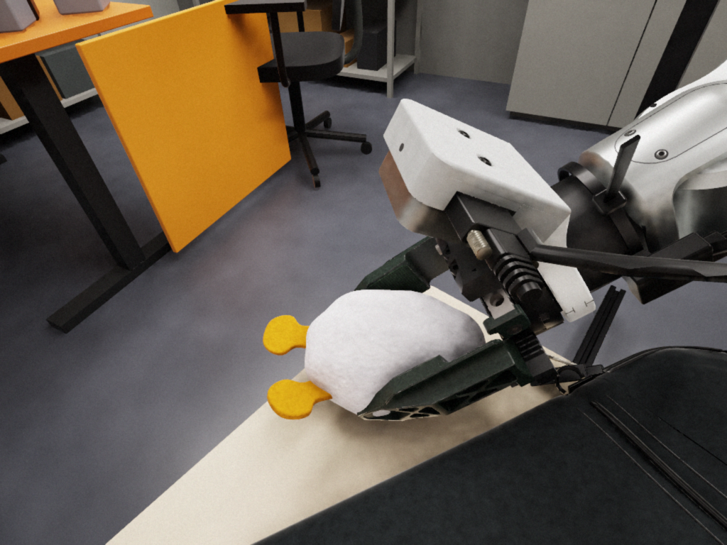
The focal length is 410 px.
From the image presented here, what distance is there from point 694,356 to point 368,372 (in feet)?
0.559

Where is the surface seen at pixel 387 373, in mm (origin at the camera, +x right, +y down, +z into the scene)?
(11, 46, 184)

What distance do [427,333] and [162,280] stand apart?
1406mm

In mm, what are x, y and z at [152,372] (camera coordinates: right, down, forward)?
(-587, 280, 1134)

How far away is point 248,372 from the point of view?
1126 mm

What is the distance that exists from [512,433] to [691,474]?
2.59 inches

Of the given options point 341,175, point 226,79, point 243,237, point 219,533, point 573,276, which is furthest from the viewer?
point 341,175

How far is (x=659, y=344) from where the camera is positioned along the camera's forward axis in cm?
114.7

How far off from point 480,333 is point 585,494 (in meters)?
0.081

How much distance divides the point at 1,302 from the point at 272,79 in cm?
120.7

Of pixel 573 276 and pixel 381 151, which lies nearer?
pixel 573 276

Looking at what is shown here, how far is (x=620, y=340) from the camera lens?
45.72 inches

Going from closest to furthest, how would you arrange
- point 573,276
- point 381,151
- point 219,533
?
point 573,276 < point 219,533 < point 381,151

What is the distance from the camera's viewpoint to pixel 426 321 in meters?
0.195

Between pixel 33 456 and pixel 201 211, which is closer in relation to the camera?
pixel 33 456

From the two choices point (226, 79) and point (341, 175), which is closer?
point (226, 79)

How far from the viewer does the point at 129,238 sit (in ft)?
4.427

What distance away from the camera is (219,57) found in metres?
1.343

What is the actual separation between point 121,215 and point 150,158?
22.3 centimetres

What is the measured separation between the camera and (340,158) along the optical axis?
6.464 feet

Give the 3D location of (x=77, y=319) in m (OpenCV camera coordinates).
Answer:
(-0.888, 0.146, 1.261)

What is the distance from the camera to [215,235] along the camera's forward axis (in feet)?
5.154

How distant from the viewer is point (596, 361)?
1114 mm
